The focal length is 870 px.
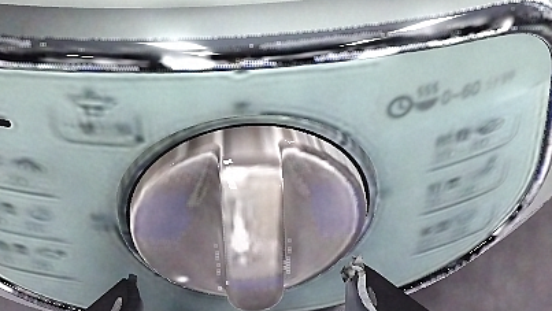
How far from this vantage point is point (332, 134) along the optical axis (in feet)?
0.443

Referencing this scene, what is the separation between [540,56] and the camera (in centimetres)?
14.3

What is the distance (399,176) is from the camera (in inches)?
5.81

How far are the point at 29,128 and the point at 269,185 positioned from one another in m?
0.038

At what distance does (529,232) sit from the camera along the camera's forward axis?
247 millimetres

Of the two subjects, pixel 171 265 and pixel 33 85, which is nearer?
pixel 33 85

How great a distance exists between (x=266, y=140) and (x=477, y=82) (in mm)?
36

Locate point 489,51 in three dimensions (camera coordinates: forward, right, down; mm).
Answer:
(136, 33, -16)

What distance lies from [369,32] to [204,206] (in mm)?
38

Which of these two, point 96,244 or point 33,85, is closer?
point 33,85

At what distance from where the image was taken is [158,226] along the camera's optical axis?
0.463 ft

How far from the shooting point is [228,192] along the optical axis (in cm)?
12.9

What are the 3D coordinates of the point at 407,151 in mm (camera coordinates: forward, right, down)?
(144, 22, -1)

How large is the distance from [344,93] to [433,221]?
0.040m

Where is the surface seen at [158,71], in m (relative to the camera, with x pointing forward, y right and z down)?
(0.123, -0.017, -0.012)

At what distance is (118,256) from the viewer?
15.3 cm

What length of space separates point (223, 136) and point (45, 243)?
0.044 metres

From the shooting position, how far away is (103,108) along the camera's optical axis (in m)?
0.129

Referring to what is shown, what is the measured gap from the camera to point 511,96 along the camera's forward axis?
0.478 feet

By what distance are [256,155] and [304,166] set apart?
0.010 m
